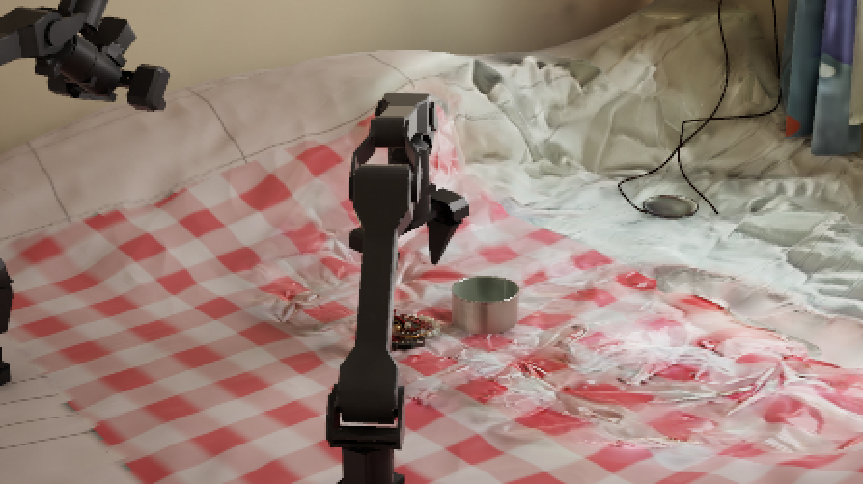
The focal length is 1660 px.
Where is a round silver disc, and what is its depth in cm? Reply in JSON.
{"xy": [667, 211], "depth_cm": 285.2}
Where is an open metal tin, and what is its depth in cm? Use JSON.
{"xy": [489, 309], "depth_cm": 238.9}
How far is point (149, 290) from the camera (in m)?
2.533
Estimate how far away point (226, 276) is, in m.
2.588
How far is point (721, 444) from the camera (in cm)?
210.4
